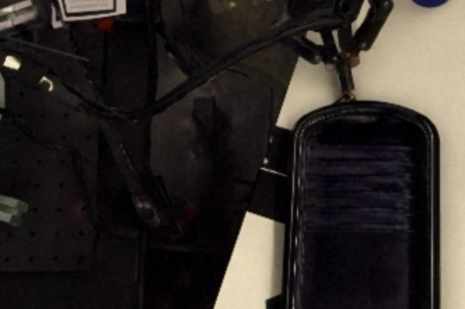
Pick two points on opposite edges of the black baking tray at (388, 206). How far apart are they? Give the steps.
Physical span ≈ 15.4 cm
Edge pixels: (284, 227), (439, 227)
Apparent span = 439 − 284 = 155 px
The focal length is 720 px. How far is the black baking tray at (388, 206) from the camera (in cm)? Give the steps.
Depth = focal length × physical span / apparent span = 720 × 15.4 / 155 = 71.5 cm
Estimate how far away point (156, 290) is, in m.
1.540
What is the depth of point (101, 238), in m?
0.741
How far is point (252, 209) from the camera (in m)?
0.770
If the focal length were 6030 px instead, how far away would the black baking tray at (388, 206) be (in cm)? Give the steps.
Depth = focal length × physical span / apparent span = 6030 × 15.4 / 155 = 599.1 cm
